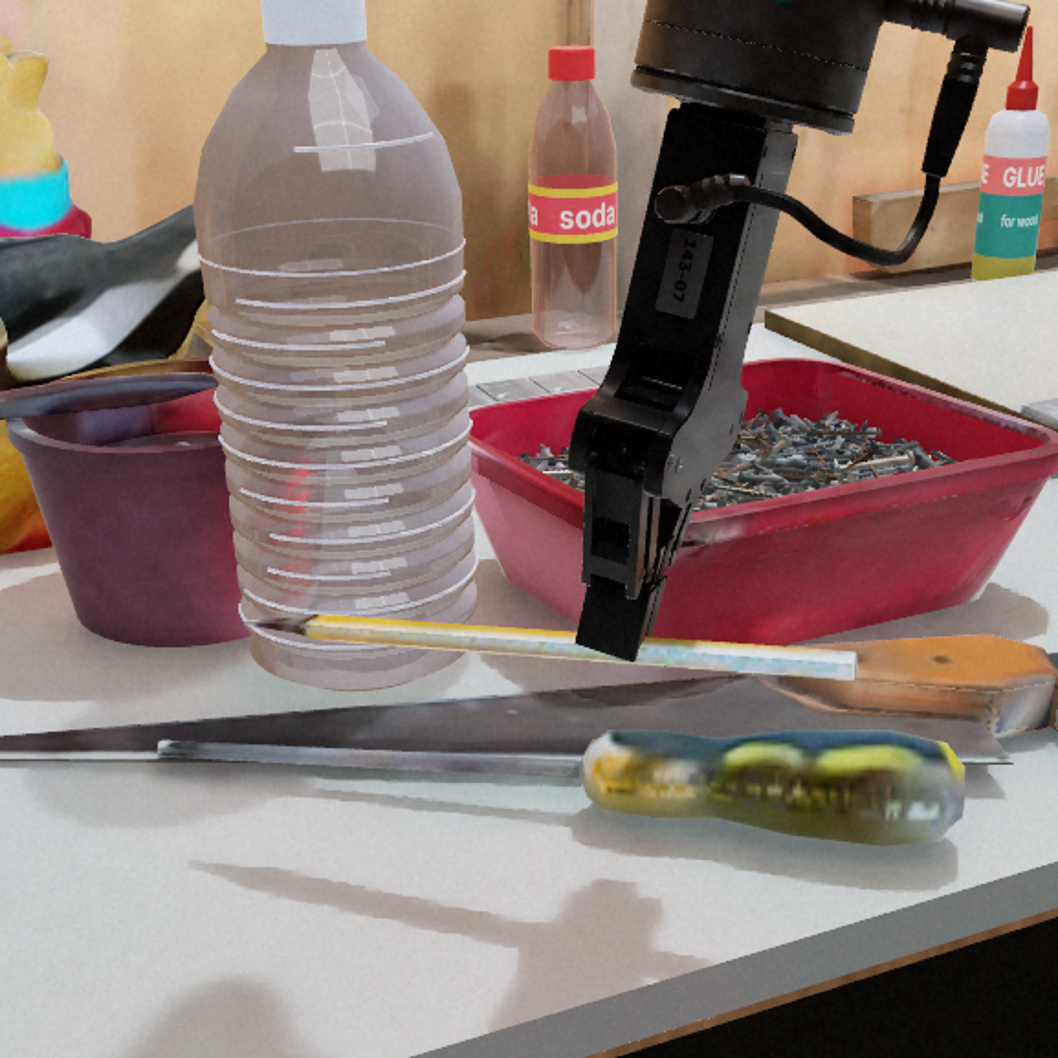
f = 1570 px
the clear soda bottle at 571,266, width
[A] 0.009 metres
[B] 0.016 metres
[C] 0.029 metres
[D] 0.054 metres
[D]
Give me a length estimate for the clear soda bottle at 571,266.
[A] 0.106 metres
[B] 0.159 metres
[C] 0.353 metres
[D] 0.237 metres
[B]
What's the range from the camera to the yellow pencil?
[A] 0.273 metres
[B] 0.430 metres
[B]
